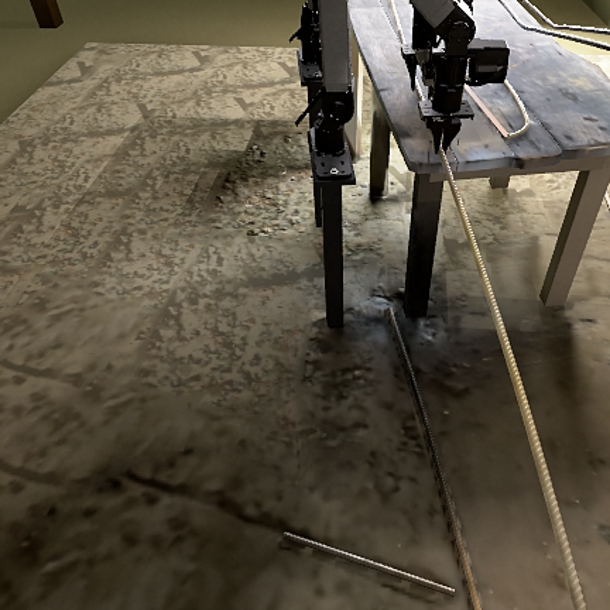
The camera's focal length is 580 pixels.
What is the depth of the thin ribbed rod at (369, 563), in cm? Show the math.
Actual span ≈ 34.2 cm
Opposite edges: (283, 534), (454, 593)
Span in pixels = √((454 - 283)² + (593 - 534)²) = 181 px
Depth = focal length · actual span / span in pixels = 580 · 34.2 / 181 = 109.6 cm
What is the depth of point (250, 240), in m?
1.852
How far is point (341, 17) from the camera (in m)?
1.004
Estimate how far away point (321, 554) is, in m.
1.136
